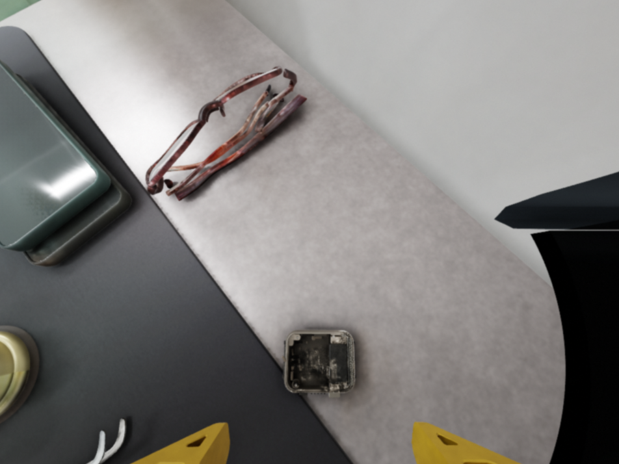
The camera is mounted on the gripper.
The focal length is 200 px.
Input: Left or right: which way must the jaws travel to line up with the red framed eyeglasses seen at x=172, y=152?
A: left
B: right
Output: A
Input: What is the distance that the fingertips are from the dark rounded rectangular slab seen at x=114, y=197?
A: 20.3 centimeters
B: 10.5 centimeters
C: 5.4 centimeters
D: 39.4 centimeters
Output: A
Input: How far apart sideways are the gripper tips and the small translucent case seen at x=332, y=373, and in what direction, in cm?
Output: Right by 0.9 centimeters.
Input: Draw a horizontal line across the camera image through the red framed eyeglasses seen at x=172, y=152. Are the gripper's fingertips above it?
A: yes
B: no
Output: B
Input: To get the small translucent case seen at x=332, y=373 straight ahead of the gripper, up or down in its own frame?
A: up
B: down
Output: B
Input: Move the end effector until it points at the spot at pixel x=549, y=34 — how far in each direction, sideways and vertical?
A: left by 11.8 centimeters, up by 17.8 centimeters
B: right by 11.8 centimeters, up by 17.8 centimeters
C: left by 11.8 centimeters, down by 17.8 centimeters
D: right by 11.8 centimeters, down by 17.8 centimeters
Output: B
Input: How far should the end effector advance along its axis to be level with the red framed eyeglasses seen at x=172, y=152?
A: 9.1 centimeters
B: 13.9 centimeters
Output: A
